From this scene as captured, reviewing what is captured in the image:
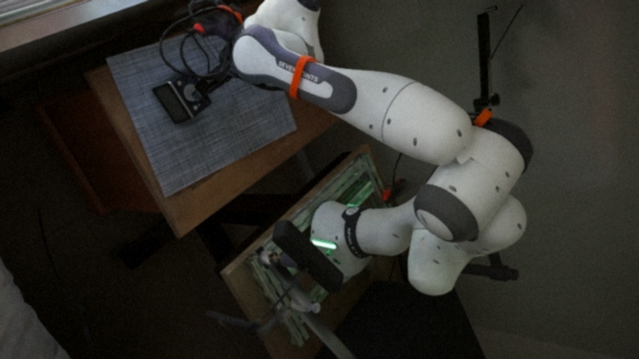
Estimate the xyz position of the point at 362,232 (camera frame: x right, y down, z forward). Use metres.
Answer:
(0.100, 0.124, 1.195)

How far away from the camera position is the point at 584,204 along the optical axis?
152.4cm

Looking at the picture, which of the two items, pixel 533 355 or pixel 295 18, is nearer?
pixel 295 18

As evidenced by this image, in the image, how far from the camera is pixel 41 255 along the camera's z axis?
1560 mm

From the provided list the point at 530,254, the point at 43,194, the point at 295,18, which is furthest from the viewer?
the point at 530,254

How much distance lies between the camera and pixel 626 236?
1.49 meters

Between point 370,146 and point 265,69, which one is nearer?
point 265,69

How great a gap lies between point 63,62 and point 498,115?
1.37m

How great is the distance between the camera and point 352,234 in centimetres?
121.4

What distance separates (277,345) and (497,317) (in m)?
1.09

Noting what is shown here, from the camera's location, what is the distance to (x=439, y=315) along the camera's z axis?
1.31 metres

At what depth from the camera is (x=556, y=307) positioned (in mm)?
1794

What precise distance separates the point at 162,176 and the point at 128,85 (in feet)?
0.71

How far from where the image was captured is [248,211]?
1500 mm

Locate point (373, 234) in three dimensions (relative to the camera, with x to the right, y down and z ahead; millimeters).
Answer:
(125, 127, 1169)

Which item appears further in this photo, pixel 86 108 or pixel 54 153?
pixel 54 153

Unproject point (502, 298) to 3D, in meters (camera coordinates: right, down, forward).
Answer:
(0.694, 0.454, 1.939)

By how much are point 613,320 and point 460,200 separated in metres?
1.27

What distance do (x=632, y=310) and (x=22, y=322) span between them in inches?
66.39

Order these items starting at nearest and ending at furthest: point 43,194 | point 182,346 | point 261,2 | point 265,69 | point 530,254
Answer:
point 265,69 → point 261,2 → point 43,194 → point 530,254 → point 182,346

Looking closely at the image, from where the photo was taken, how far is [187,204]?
1.22m

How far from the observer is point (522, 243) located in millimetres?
1742

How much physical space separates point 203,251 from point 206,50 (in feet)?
3.03
